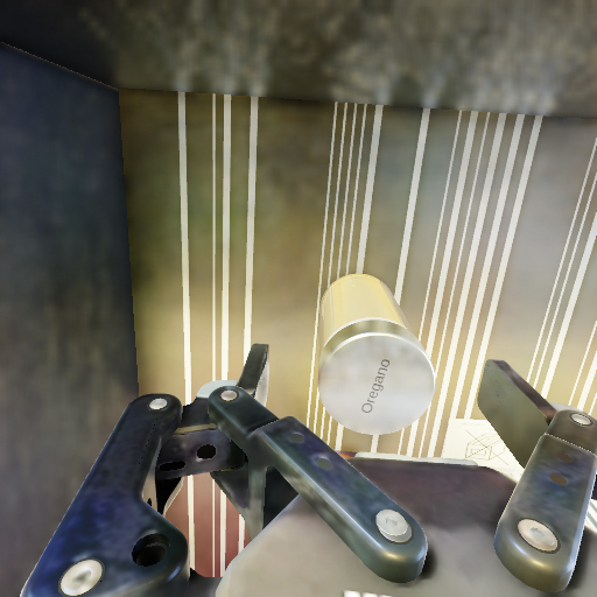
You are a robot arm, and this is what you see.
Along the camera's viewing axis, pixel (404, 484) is 8.5 centimetres out.
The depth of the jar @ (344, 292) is 19.4 centimetres.
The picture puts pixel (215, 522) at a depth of 29.3 centimetres.
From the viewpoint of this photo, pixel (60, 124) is 16.2 centimetres away.
